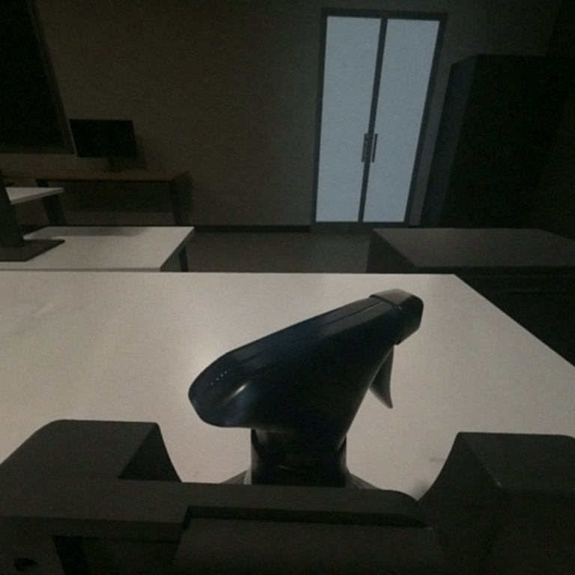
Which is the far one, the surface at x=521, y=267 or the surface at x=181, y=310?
the surface at x=521, y=267

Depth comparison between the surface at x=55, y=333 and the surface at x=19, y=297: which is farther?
the surface at x=19, y=297

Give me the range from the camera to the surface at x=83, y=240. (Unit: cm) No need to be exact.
100 cm

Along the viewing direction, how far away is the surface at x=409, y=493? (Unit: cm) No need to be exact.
30 cm

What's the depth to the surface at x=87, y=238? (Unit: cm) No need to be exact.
103 cm

